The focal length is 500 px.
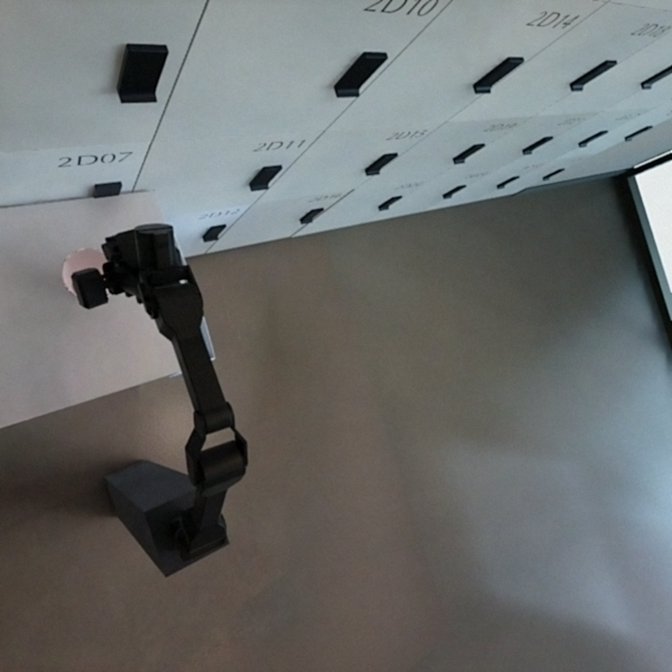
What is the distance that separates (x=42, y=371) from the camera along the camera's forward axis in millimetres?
949

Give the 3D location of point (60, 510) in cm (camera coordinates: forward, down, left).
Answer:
(157.3, 55.0, 86.7)

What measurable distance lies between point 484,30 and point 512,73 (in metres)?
0.277

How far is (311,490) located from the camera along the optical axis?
6.604 feet

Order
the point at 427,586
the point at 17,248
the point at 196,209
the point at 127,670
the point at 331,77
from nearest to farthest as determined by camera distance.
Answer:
the point at 331,77 < the point at 17,248 < the point at 196,209 < the point at 127,670 < the point at 427,586

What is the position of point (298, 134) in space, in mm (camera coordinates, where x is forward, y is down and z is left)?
(1074, -434, 80)

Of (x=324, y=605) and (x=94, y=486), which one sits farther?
(x=324, y=605)

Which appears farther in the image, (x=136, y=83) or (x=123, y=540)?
(x=123, y=540)

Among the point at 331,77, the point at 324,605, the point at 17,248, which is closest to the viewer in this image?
the point at 331,77

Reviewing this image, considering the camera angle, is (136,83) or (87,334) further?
(87,334)

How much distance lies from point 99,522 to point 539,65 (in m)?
1.797

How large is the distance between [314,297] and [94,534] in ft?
3.895

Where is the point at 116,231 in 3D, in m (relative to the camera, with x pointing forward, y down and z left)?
(1.053, -0.221, 0.462)

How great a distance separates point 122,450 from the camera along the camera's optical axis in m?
1.687

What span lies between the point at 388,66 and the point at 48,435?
1.459 meters

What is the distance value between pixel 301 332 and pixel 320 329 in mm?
94

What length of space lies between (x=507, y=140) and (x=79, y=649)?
2130 mm

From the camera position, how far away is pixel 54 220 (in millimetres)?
996

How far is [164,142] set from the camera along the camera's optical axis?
915mm

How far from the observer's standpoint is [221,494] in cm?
80.2

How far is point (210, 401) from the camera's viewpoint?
0.704 metres

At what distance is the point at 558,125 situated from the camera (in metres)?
1.699

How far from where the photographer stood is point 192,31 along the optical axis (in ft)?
2.106
